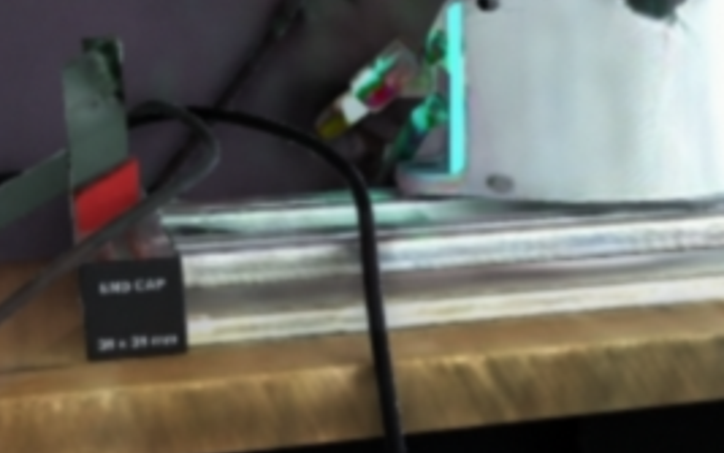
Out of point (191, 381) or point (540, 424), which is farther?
point (540, 424)

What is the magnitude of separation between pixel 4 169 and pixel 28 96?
0.040 m

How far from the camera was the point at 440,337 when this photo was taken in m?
0.435

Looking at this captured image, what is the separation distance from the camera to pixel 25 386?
1.243 feet

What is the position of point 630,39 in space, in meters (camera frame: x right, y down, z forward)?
(0.111, -0.077, 0.474)

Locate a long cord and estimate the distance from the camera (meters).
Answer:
(394, 424), 0.389 meters

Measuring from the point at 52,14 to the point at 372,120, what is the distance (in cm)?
18.0

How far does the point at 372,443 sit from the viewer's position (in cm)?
45.9

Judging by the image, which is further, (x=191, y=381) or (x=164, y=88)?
(x=164, y=88)

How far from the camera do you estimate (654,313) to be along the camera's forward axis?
468 mm

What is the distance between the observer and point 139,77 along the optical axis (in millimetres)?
560

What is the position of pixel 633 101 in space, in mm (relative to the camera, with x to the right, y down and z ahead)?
(114, -51, 477)

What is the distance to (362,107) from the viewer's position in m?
0.582

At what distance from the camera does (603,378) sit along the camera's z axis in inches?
17.01

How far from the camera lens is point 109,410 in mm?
377

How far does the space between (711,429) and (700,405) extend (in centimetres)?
1.4

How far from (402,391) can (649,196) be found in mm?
147
